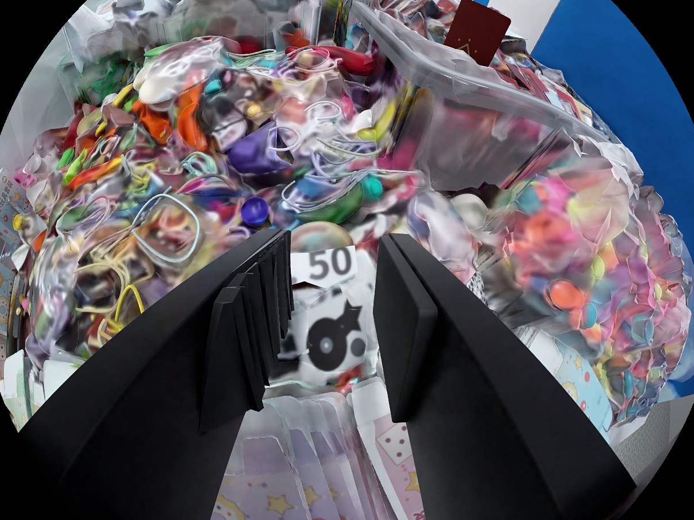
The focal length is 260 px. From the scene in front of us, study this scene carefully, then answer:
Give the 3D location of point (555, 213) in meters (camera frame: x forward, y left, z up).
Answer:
(0.119, -0.127, 0.029)

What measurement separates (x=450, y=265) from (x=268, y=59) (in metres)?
0.230

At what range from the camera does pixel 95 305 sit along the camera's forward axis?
9.8 centimetres

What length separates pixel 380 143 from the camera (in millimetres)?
178

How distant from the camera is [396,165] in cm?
17.4

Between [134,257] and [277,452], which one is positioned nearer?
[277,452]

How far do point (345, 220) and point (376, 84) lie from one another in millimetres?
124

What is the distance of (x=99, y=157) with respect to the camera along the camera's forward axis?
0.450ft

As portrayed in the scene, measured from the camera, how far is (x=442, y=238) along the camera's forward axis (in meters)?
0.159

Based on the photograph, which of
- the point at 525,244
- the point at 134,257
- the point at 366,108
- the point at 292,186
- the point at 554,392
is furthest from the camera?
the point at 366,108

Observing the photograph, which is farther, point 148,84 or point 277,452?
point 148,84

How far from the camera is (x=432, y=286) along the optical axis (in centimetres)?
4.0

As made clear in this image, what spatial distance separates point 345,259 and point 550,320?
13.2cm

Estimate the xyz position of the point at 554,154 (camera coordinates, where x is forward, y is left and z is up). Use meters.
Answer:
(0.122, -0.139, 0.072)

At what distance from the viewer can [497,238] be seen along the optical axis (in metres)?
0.153

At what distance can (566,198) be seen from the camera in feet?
0.388

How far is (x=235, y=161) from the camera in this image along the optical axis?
0.166 metres

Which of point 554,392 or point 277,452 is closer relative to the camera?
point 554,392

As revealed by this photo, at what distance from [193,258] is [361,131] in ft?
0.509

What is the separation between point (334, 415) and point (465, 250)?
12.7 centimetres

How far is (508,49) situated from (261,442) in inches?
16.58

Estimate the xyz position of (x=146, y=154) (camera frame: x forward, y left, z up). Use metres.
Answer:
(0.150, 0.162, 0.085)

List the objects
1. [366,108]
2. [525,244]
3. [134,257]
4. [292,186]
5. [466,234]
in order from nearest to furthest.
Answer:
[134,257]
[525,244]
[466,234]
[292,186]
[366,108]
